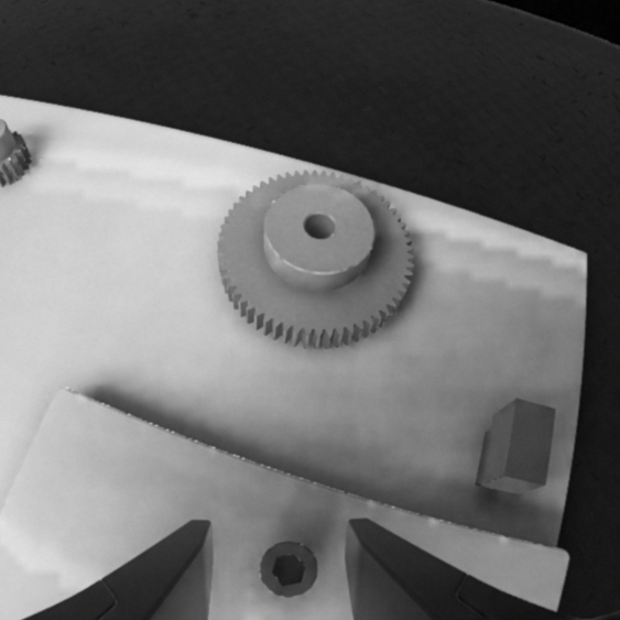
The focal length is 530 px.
Question: For this image, determine the depth of the large grey gear seen at x=273, y=264. Measure in cm. Number only.
Answer: 15.7

Question: Give the depth of the grey block plug seen at x=524, y=470 relative to the camera. Measure in cm. Number only.
Answer: 12.1

Question: Compute the depth of the surface at x=459, y=234 in camera coordinates. Measure in cm. Number only.
Answer: 18.4

